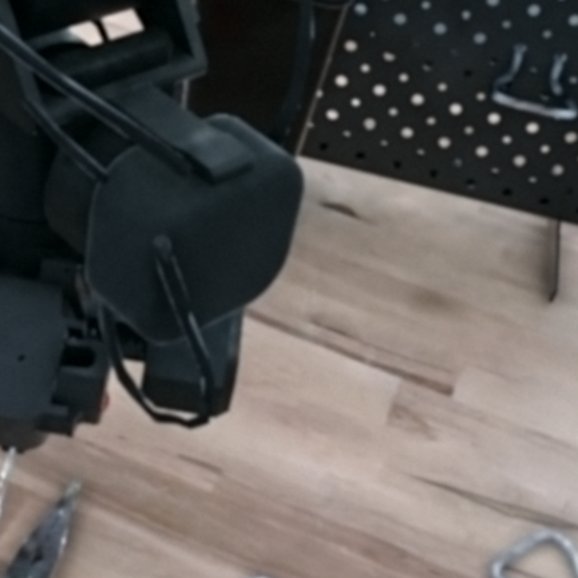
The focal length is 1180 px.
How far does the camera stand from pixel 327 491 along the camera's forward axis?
2.060ft

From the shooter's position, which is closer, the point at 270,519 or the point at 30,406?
the point at 30,406

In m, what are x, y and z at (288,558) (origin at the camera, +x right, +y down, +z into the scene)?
(0.000, 0.135, 0.590)

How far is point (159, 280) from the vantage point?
371mm

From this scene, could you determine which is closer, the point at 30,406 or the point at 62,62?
the point at 62,62

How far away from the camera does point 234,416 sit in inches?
25.76

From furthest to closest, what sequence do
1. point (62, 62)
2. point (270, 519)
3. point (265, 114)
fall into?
point (265, 114), point (270, 519), point (62, 62)

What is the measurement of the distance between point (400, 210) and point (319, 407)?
0.208 meters

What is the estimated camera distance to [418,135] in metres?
0.794

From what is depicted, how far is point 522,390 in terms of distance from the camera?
2.357 feet

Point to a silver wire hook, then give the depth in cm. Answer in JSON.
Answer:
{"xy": [502, 559], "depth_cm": 61.2}

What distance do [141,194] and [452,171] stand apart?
469mm

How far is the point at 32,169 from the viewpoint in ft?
1.379

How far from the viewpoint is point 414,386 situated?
702 mm

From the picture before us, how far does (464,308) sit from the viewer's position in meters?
0.765

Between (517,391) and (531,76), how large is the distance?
0.655 feet

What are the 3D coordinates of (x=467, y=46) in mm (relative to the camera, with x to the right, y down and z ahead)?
(111, -152, 752)

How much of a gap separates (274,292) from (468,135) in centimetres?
17.0
